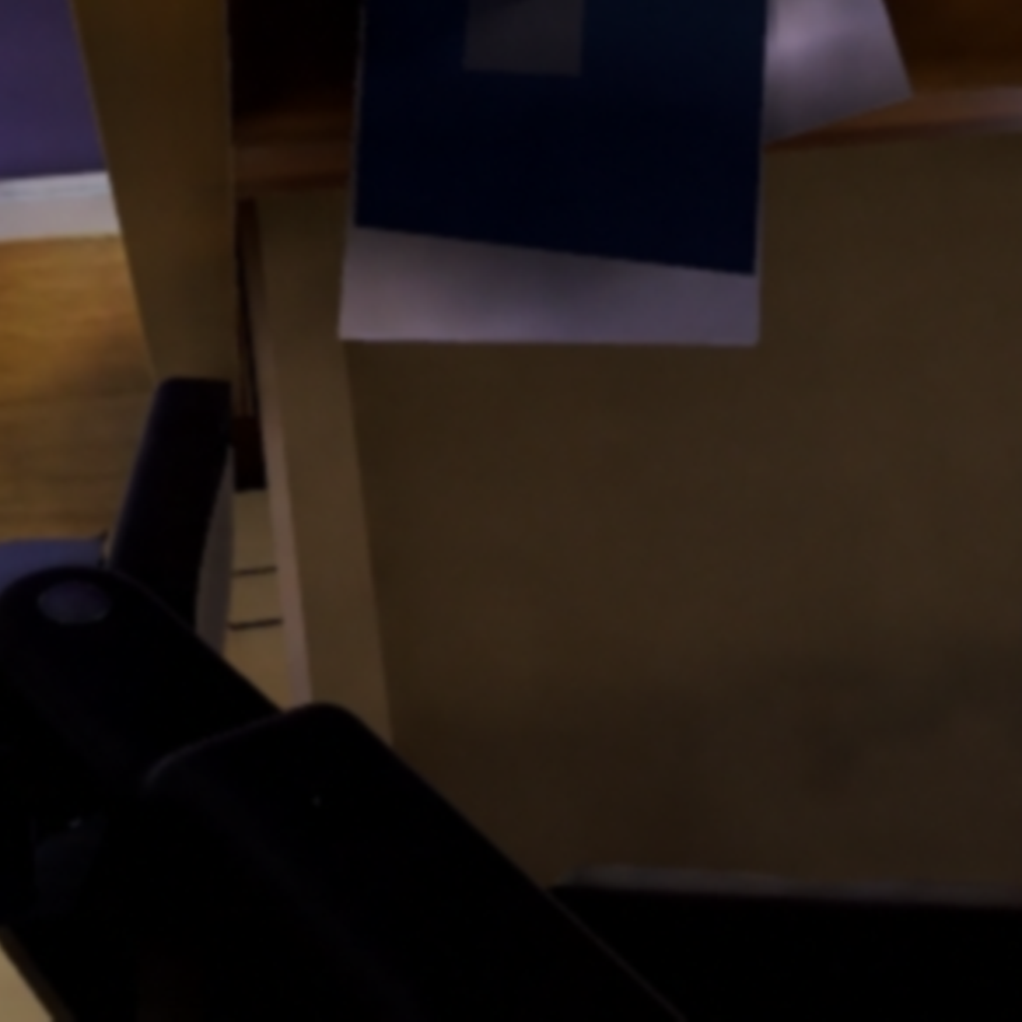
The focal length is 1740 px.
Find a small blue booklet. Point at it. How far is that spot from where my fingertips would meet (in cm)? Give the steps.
Where the fingertips would meet: at (631, 454), depth: about 17.3 cm
Small blue booklet: at (600, 173), depth: about 21.9 cm
Ahead = object depth - fingertip depth = 21.9 - 17.3 = 4.6 cm
Right of the fingertips: about 0.0 cm
Down from the fingertips: about -3.4 cm
Straight-line distance = sqrt(ahead^2 + right^2 + down^2) = sqrt(4.6^2 + 0.0^2 + (-3.4)^2) = 5.7 cm
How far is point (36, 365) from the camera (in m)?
1.32
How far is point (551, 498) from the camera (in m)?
0.34
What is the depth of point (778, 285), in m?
0.35
